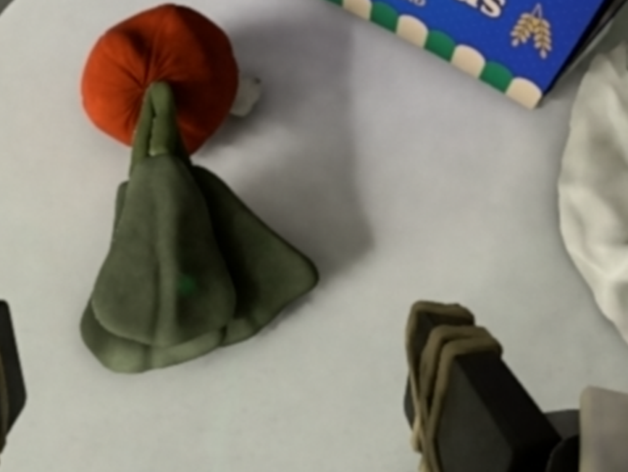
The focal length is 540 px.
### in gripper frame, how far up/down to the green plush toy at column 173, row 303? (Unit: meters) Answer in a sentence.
Shift 0.05 meters down.

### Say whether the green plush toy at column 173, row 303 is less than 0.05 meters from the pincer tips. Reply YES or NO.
NO

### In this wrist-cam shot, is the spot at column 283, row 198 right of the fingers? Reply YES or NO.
YES

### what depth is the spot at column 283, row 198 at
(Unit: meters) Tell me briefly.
Estimated at 0.28 meters.

